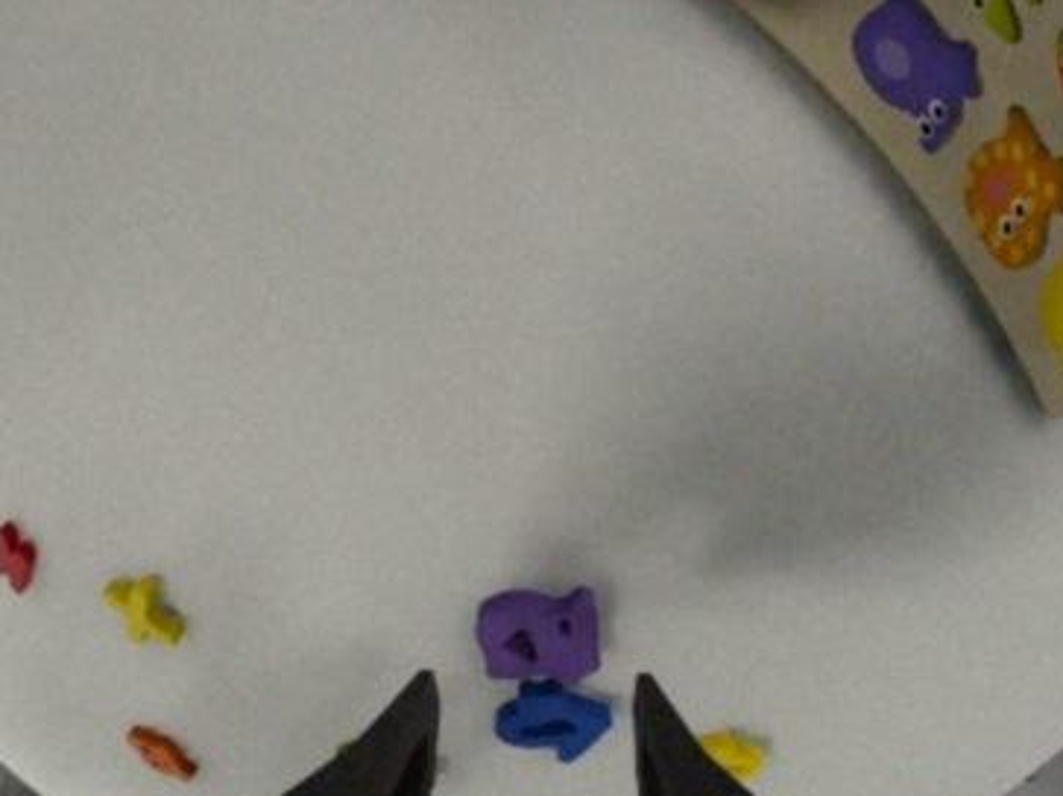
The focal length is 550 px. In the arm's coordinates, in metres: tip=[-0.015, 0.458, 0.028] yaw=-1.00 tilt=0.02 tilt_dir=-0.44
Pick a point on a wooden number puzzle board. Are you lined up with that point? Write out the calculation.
Wooden number puzzle board: at (1046, 80)
Where the gripper would land: (536, 626)
Gap right in the image ≈ 0.136 m
Gap up in the image ≈ 0.158 m
Image right, in the arm's axes = (cos(yaw), sin(yaw)) = (cos(-1.00), sin(-1.00)) = (0.540, -0.841)
Image up, in the arm's axes = (-sin(yaw), cos(yaw)) = (0.841, 0.540)
Move = gap right × image right + gap up × image up = 0.136 × (0.540, -0.841) + 0.158 × (0.841, 0.540) = (0.206, -0.029) m
New position = tip + move = (-0.015, 0.458) + (0.206, -0.029) = (0.191, 0.429) m
Length of the move = √(0.206² + (-0.029)²) = 0.208 m
Lined up (within 0.02 m)? 0.208 ≥ 0.02, so no
